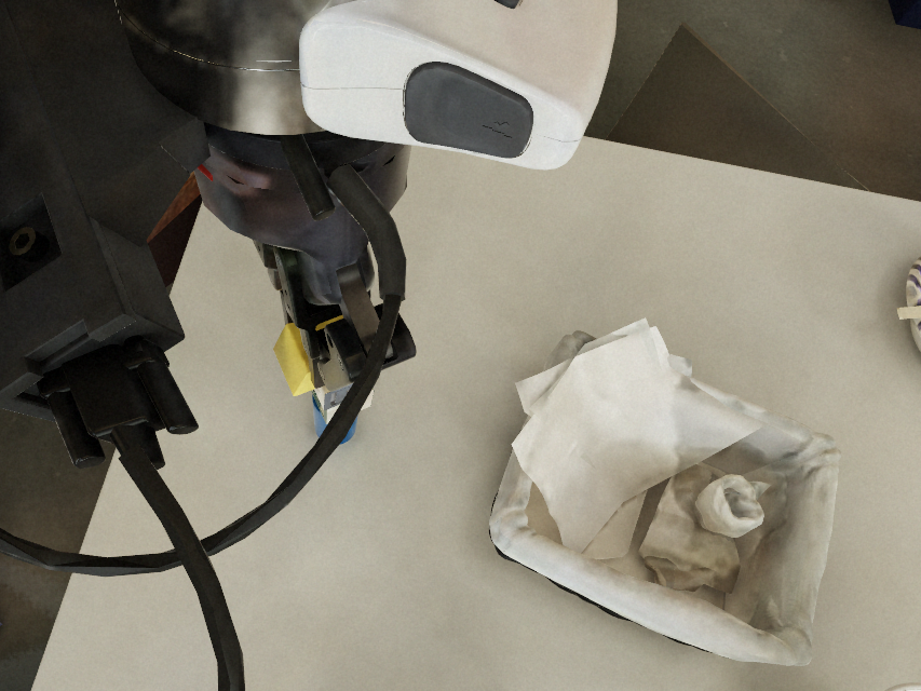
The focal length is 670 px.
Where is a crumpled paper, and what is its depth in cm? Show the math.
Position in the image: (705, 530)
Edge pixels: (685, 570), (726, 474)
Apparent size = √((726 - 685)² + (570 - 474)²) = 104 px
True size ≈ 6.9 cm
Depth = focal length × true size / apparent size = 670 × 6.9 / 104 = 44.5 cm
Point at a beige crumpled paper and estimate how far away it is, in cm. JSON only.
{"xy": [680, 579], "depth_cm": 42.5}
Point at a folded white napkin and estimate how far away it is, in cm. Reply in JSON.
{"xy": [610, 450], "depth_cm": 43.5}
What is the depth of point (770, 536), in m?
0.423
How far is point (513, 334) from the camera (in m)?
0.523
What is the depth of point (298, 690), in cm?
40.2
